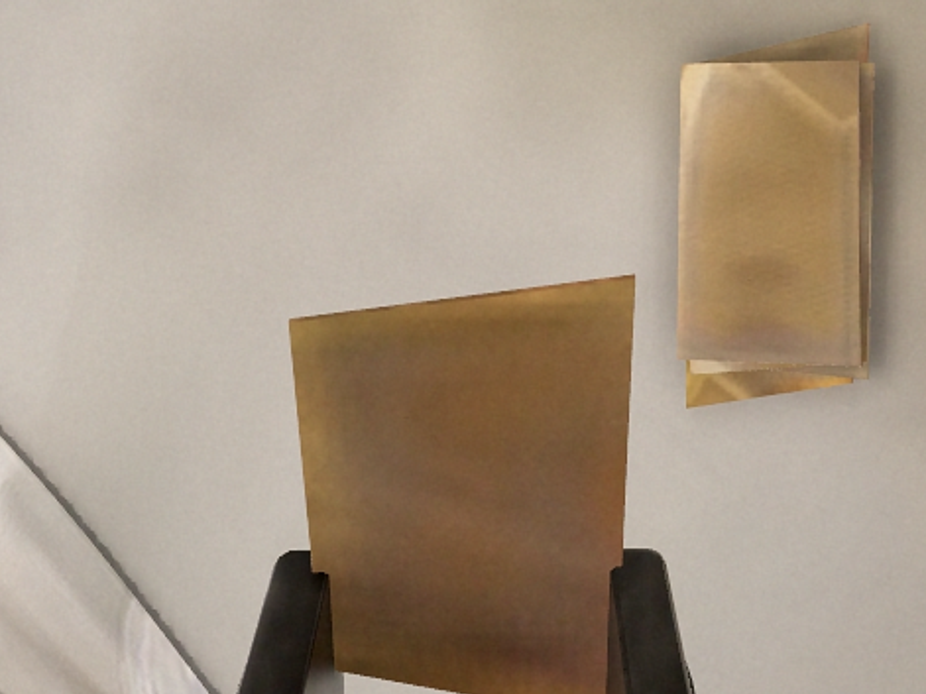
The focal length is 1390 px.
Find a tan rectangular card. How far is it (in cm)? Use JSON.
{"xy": [449, 433], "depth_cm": 13.7}
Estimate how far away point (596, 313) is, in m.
0.132
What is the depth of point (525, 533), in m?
0.141
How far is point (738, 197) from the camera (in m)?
0.296
